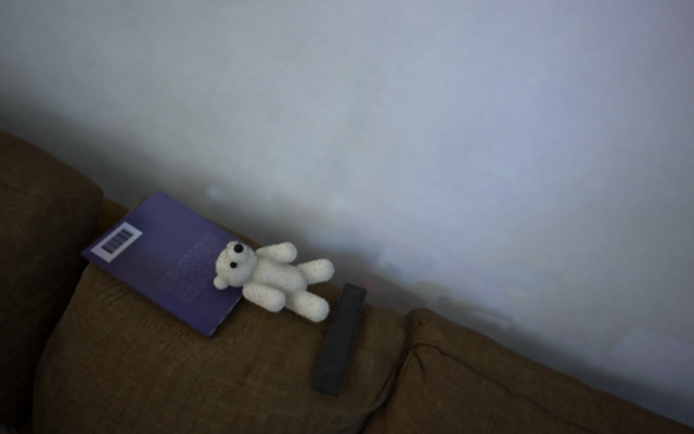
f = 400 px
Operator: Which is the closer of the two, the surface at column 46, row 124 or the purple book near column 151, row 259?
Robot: purple book near column 151, row 259
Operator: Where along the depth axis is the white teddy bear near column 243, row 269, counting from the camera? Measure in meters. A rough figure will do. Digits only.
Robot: 0.59
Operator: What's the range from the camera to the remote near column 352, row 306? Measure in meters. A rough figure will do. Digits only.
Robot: 0.65
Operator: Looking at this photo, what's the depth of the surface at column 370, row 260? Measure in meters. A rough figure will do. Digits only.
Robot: 0.82
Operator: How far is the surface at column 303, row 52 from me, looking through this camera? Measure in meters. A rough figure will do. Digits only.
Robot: 0.59
